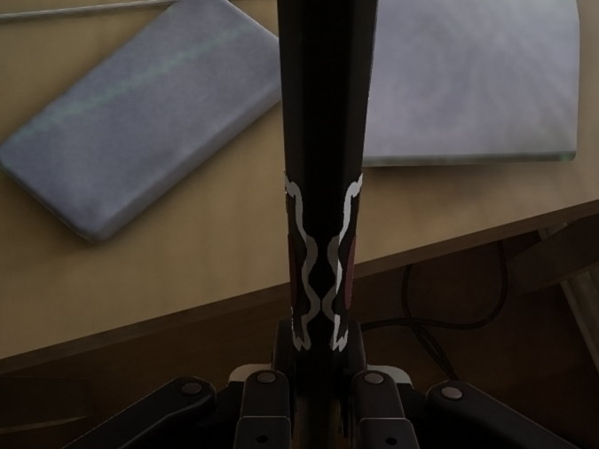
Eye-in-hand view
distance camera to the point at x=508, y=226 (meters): 0.204
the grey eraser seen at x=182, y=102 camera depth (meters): 0.196
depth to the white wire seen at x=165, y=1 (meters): 0.226
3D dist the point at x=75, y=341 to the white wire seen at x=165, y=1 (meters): 0.146
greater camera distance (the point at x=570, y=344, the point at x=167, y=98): point at x=570, y=344
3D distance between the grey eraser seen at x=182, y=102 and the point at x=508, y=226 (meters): 0.135
